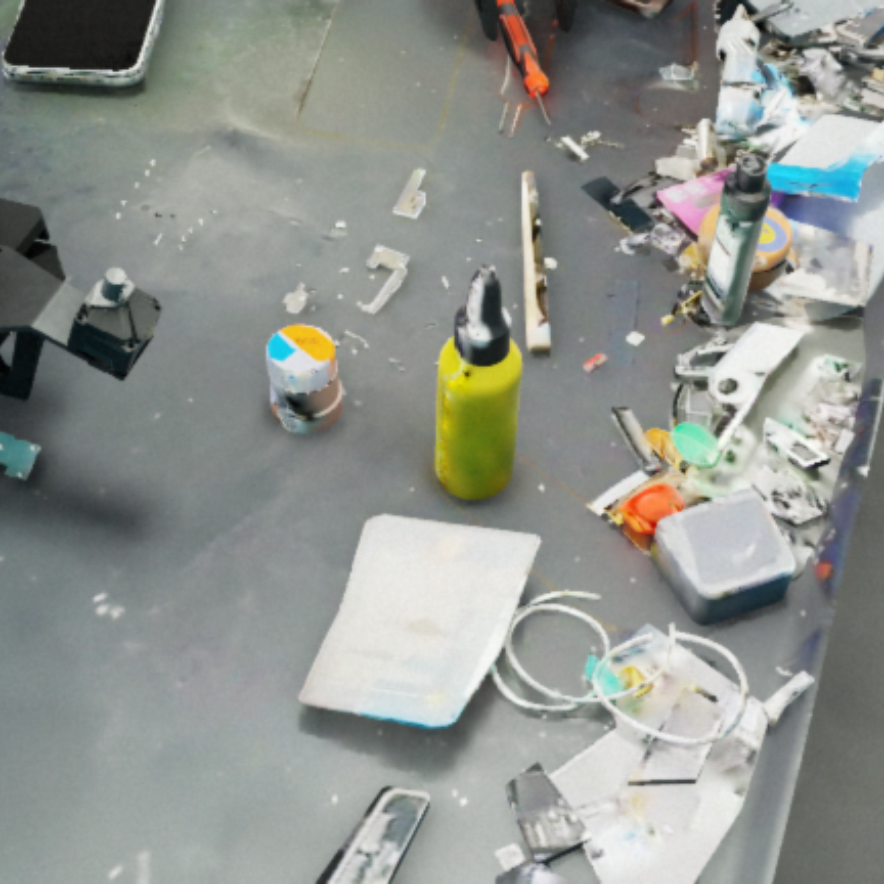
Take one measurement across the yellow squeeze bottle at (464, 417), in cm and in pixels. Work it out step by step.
Real size: about 3.5 cm
Edge pixels: (436, 416), (517, 419)
Size in the image = sqrt((517 - 436)^2 + (419 - 416)^2) = 81 px
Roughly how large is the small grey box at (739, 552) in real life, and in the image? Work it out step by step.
Real size: about 5.4 cm
Edge pixels: (665, 581), (783, 536)
Size in the image = sqrt((783 - 665)^2 + (581 - 536)^2) = 126 px
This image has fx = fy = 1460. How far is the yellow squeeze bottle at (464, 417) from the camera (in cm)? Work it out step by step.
Depth = focal length * real size / size in the image = 1460 * 3.5 / 81 = 63.1 cm
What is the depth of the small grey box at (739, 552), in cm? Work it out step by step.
Depth = focal length * real size / size in the image = 1460 * 5.4 / 126 = 62.6 cm
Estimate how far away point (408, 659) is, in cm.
57.1
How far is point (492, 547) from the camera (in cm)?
60.3
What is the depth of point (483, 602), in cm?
58.5
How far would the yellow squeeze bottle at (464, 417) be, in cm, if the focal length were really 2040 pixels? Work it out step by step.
Depth = focal length * real size / size in the image = 2040 * 3.5 / 81 = 88.1 cm
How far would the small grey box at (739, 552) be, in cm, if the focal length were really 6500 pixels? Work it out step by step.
Depth = focal length * real size / size in the image = 6500 * 5.4 / 126 = 278.6 cm
